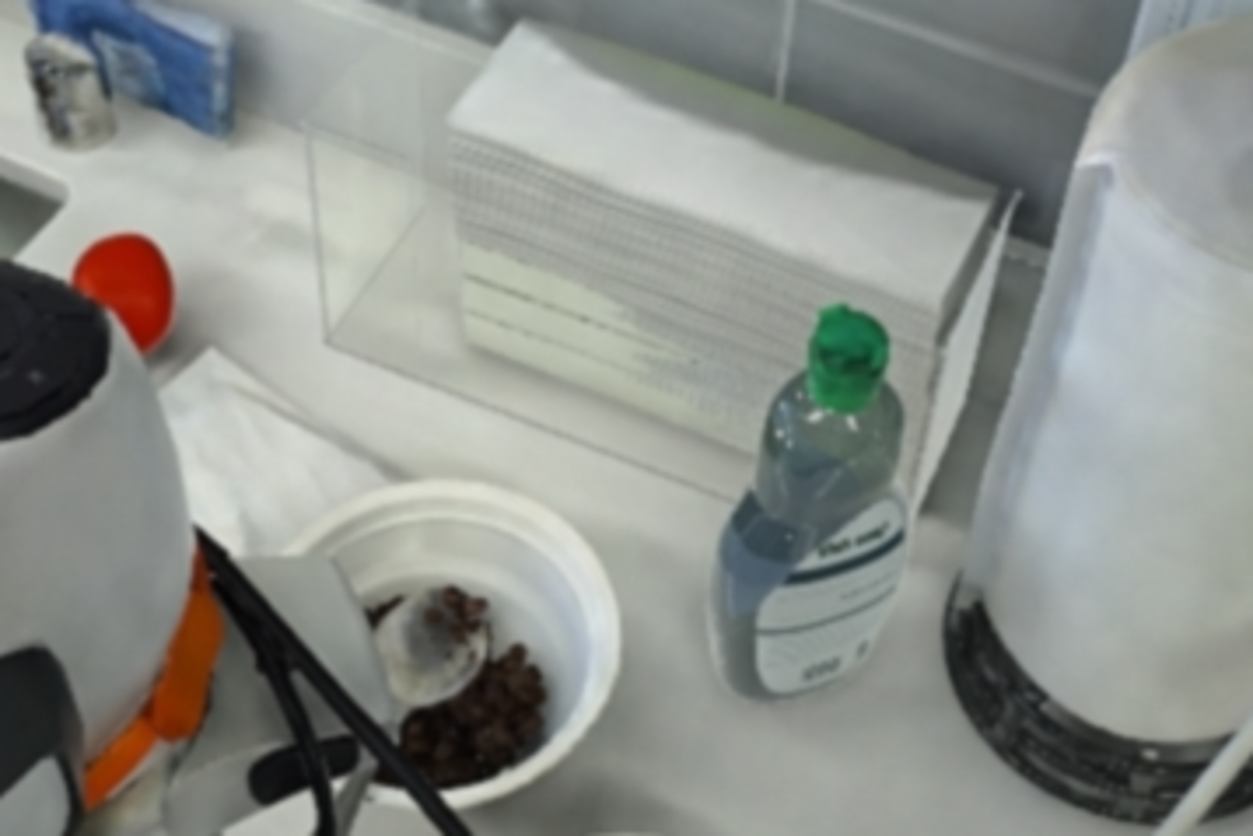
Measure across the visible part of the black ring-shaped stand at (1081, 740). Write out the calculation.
Real span ≈ 11.9 cm
Edge pixels: (941, 636), (1161, 800)
Apparent span = √((1161 − 941)² + (800 − 636)²) = 274 px
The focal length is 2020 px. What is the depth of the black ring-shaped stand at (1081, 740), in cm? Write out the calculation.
Distance from the camera = focal length × real span / apparent span = 2020 × 11.9 / 274 = 87.7 cm
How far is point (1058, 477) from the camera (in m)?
0.771
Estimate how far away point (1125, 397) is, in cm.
71.7
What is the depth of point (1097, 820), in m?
0.862
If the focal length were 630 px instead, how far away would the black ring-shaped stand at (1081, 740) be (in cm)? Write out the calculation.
Distance from the camera = focal length × real span / apparent span = 630 × 11.9 / 274 = 27.4 cm
